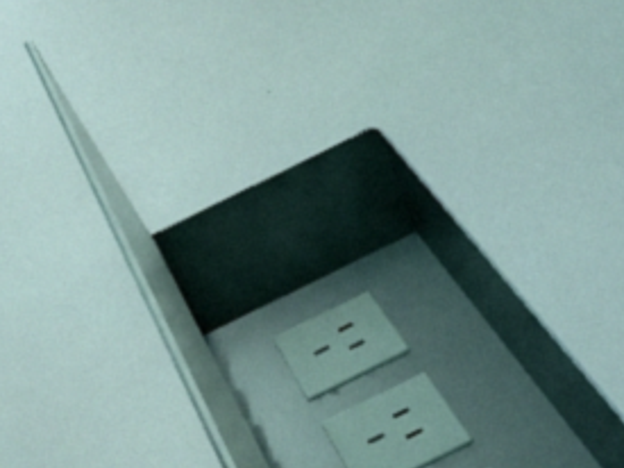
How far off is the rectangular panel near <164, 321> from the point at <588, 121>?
About 0.260 metres, straight-line.
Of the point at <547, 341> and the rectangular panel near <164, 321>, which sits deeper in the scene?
The point at <547, 341>, I'd say.
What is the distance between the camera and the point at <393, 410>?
Approximately 0.659 metres.
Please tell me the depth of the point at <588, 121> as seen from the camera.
It's 0.668 metres away.
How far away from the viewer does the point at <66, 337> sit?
The camera is 0.666 metres from the point at <66, 337>.
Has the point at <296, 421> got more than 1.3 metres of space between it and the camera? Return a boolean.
False
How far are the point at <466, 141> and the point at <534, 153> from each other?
~0.033 metres
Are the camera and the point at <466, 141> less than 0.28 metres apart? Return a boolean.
False
